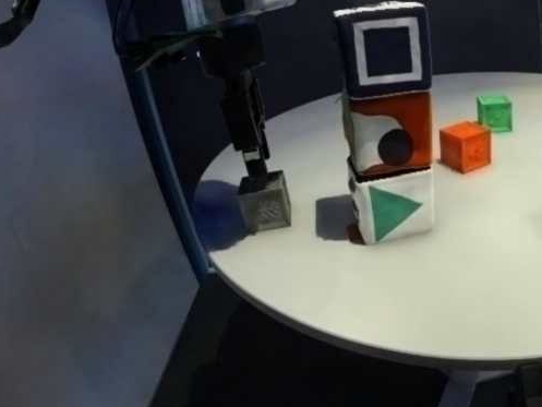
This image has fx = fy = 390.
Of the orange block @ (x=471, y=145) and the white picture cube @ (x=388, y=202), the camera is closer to the white picture cube.
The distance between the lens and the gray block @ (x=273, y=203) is 46.3 cm.
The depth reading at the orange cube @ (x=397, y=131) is 34.1 cm.
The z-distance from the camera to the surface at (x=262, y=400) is 107.1 cm.
